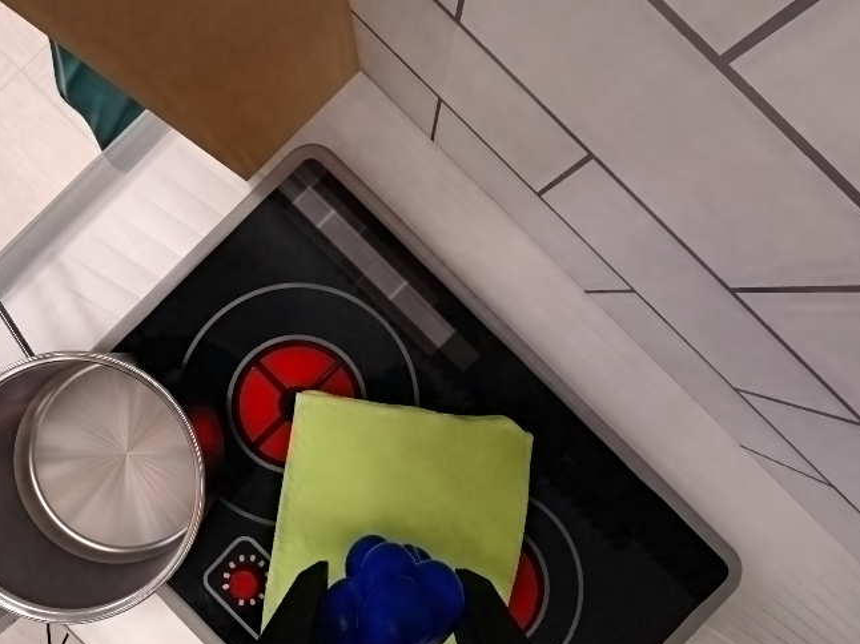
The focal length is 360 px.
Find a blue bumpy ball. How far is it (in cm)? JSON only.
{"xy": [385, 634], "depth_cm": 9.1}
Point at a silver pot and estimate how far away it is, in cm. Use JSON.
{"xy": [63, 515], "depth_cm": 15.8}
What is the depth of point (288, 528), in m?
0.151
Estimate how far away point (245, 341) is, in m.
0.161
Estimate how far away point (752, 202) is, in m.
0.069
